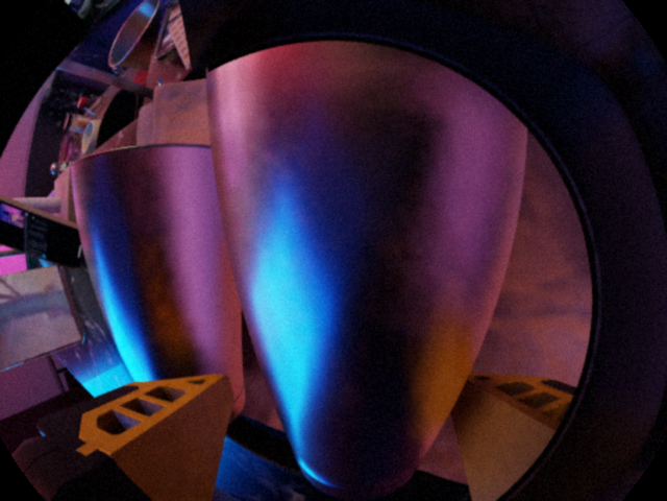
Prompt: State the gripper-frame displacement from the fingertips to the point at (519, 296).
Response: Looks like 83 millimetres right, 28 millimetres up and 18 millimetres forward.

Prompt: how far to strafe and how far to raise or lower to aim at the point at (264, 450)
Response: Shift 55 millimetres left and 110 millimetres down.

Prompt: How far does the point at (99, 316) sit to either side of the jaws?
Response: 301 millimetres left, more or less.

